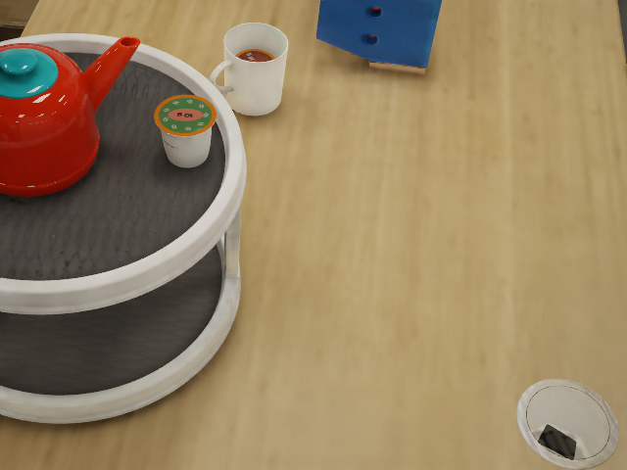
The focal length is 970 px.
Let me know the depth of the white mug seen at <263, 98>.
109.5 cm
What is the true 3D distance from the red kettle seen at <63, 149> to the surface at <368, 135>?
44.9 cm
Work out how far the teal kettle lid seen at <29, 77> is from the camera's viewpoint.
73.1 cm
